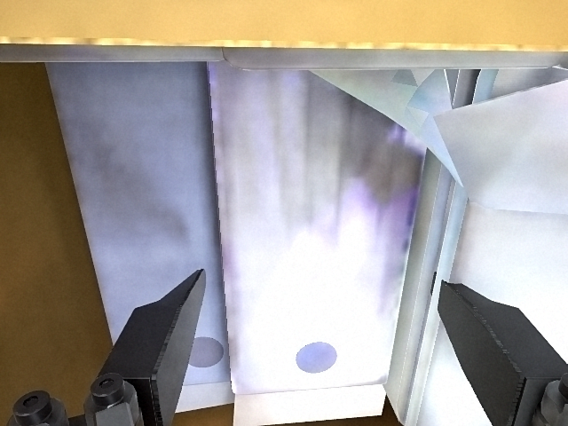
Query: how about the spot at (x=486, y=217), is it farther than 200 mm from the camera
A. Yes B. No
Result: B. No
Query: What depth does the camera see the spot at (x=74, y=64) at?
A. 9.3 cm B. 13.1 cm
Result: B. 13.1 cm
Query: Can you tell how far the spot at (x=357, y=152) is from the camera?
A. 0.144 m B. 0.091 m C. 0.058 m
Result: A. 0.144 m
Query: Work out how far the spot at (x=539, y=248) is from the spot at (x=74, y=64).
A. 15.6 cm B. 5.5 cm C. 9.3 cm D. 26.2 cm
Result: A. 15.6 cm
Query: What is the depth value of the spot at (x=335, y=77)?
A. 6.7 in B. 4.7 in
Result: B. 4.7 in
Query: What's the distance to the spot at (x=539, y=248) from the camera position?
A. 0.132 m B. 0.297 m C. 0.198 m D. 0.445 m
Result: A. 0.132 m
